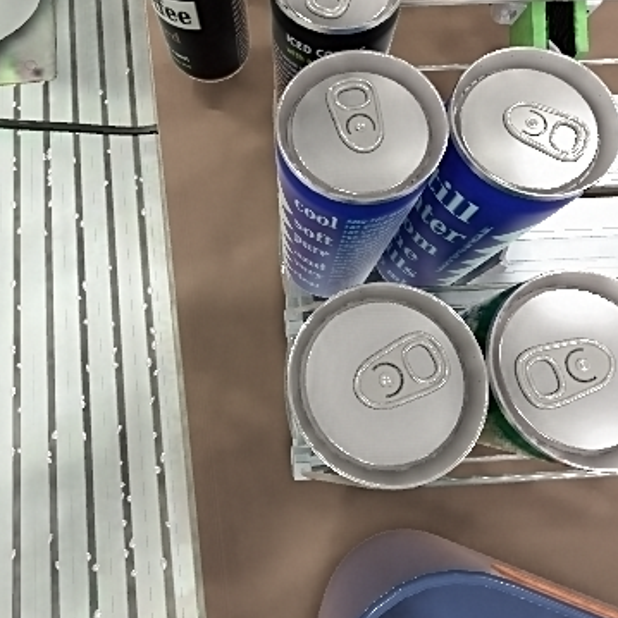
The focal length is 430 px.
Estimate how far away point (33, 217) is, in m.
0.420
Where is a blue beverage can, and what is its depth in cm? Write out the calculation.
Location: (379, 164)
Edges: (275, 124), (409, 211)
Span in pixels = sqrt((409 - 275)^2 + (211 - 124)^2) = 160 px
Physical span: about 5.1 cm
Distance = focal length * physical span / span in pixels = 430 * 5.1 / 160 = 13.7 cm
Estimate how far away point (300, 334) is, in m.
0.114
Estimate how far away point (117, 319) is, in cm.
39.8
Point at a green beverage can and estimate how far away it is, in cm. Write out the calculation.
Location: (580, 372)
Edges: (564, 268), (591, 471)
Span in pixels = sqrt((591 - 564)^2 + (471 - 268)^2) = 205 px
Physical span: about 5.2 cm
Distance = focal length * physical span / span in pixels = 430 * 5.2 / 205 = 10.9 cm
